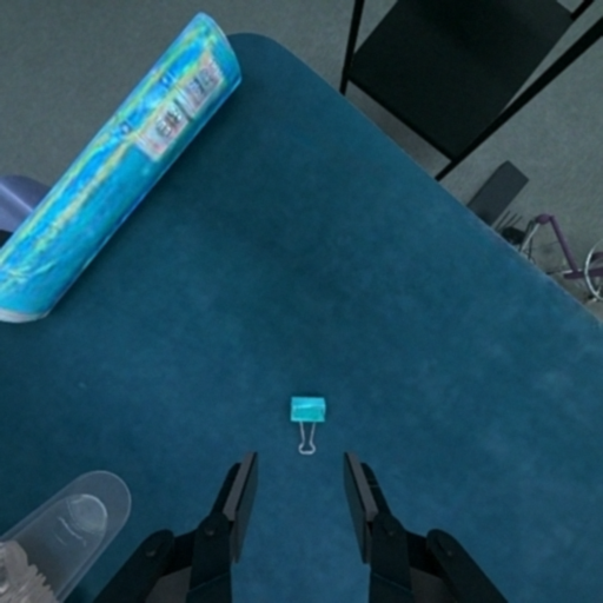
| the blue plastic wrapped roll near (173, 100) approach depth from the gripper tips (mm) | 45 |
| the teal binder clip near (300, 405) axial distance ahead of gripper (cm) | 6.9 |
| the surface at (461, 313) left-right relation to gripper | right |
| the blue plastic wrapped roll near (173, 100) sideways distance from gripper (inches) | left 4.1 |
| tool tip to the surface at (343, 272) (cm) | 16.1 |
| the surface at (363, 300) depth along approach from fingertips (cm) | 8.4 |
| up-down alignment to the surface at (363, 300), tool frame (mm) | up 102 |
